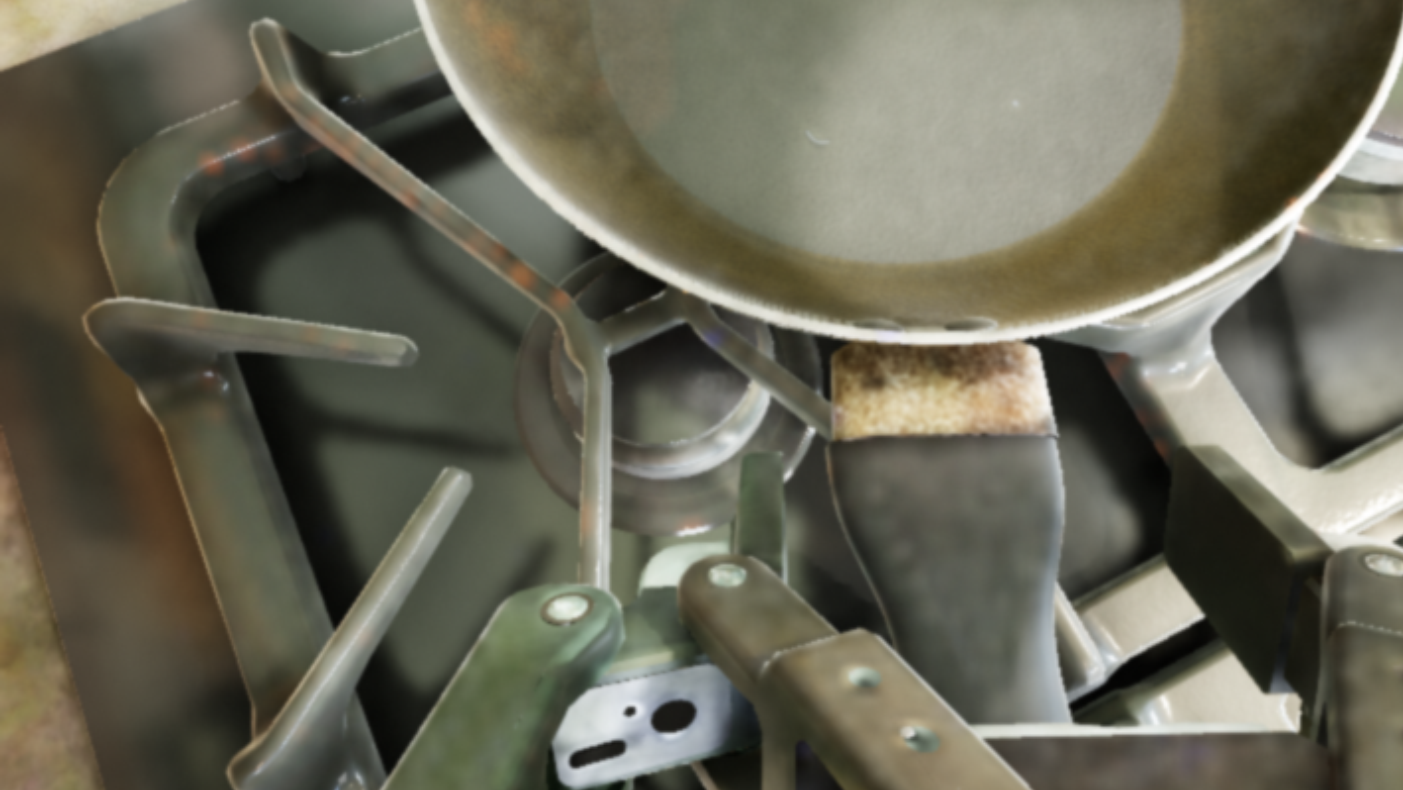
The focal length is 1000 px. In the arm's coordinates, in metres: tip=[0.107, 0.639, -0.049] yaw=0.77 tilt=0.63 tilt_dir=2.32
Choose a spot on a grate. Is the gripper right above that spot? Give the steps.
Grate: pixel (151, 313)
Where the gripper would land: (961, 496)
Gap right in the image ~ -0.168 m
Gap up in the image ~ 0.046 m
Image right, in the arm's axes = (cos(yaw), sin(yaw)) = (cos(0.77), sin(0.77)) = (0.718, 0.696)
Image up, in the arm's axes = (-sin(yaw), cos(yaw)) = (-0.696, 0.718)
Move = gap right * image right + gap up * image up = -0.168 * (0.718, 0.696) + 0.046 * (-0.696, 0.718) = (-0.153, -0.084) m
Goal = tip + move = (0.107, 0.639) + (-0.153, -0.084) = (-0.046, 0.555) m
Length of the move = sqrt((-0.153)**2 + (-0.084)**2) = 0.175 m
Lined up (within 0.02 m)? 0.175 >= 0.02, so no
